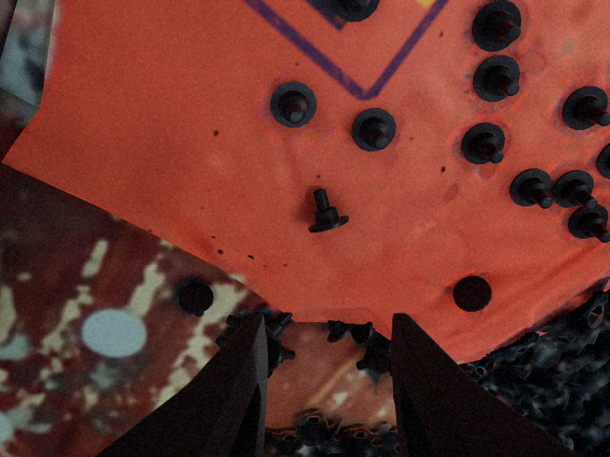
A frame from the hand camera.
Q1. Is pixel <146, 51> farther from the camera than the pin at <585, 228>, or is it the other way around?
a) pixel <146, 51>
b) the pin at <585, 228>
A1. b) the pin at <585, 228>

Q2. Is pixel <465, 416> farther from the camera than the black peg at <331, 214>, or is it the other way around?
a) the black peg at <331, 214>
b) pixel <465, 416>
A2. a) the black peg at <331, 214>

Q3. Is pixel <1, 84> farther from the camera than pixel <218, 239>, or is it the other way around?
a) pixel <218, 239>
b) pixel <1, 84>
A3. a) pixel <218, 239>

Q4. dist pixel <218, 239> to the black peg at <331, 214>?
a) 4.4 cm
b) 6.9 cm
c) 2.8 cm
d) 1.8 cm
A4. a) 4.4 cm

Q5. Distance, pixel <27, 160> to the pin at <585, 228>?
a) 19.1 cm
b) 28.3 cm
A5. a) 19.1 cm

